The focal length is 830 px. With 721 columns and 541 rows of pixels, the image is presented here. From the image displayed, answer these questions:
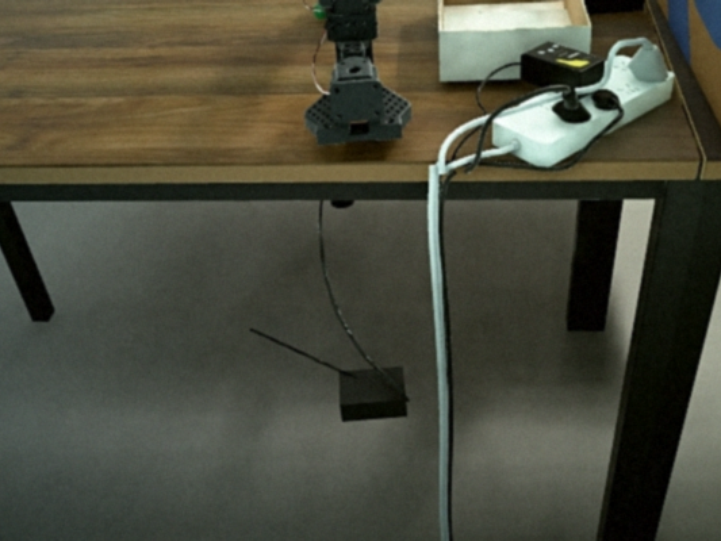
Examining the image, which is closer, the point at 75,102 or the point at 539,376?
the point at 75,102

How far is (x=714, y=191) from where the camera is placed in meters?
0.837

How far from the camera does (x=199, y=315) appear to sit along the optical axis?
1829 mm

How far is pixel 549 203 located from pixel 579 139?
1.269 m

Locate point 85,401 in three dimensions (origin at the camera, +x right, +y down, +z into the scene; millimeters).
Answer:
(-549, 261, 1651)

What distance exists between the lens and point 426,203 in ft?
6.902

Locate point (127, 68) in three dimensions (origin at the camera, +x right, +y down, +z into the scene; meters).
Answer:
(-0.302, -0.262, 1.070)

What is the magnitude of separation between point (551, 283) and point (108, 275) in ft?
3.389

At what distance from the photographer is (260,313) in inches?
71.66

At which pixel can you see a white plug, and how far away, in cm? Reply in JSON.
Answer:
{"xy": [644, 71], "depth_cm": 86.0}

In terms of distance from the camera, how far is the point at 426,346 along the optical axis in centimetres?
169.7

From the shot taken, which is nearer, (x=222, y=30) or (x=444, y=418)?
(x=444, y=418)

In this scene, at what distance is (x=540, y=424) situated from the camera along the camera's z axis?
1516 mm

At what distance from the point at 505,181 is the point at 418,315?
0.925m

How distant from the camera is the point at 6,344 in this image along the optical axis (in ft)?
5.920

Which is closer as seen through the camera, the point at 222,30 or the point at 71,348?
the point at 222,30

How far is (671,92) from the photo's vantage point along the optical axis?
2.973 feet

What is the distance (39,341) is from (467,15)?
3.953 feet
